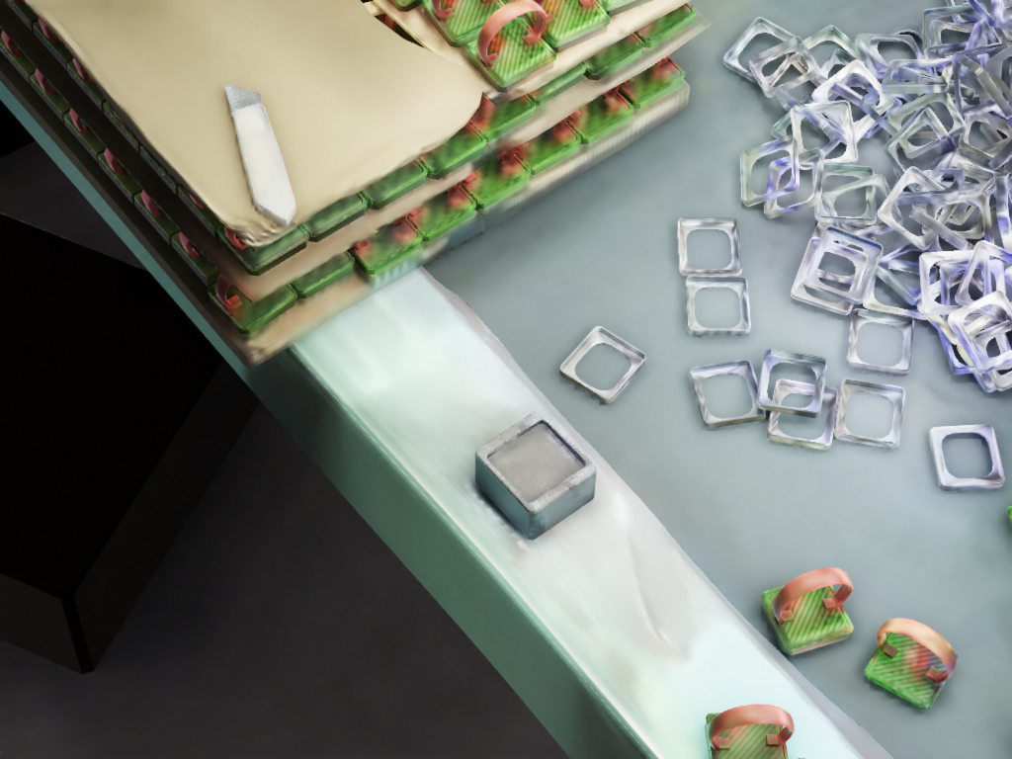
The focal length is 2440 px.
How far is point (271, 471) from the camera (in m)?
2.399
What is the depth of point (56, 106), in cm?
165.7
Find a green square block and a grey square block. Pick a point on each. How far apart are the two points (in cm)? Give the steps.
Green square block: at (801, 605), depth: about 147.0 cm
Grey square block: at (551, 479), depth: about 149.5 cm
Offset in the image plane: about 16.8 cm
Depth offset = 149.5 - 147.0 = 2.5 cm
Total distance = sqrt(offset in the image plane^2 + depth offset^2) = sqrt(16.8^2 + 2.5^2) = 17.0 cm
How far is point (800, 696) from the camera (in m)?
1.446
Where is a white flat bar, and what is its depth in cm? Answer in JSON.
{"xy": [271, 177], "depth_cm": 149.5}
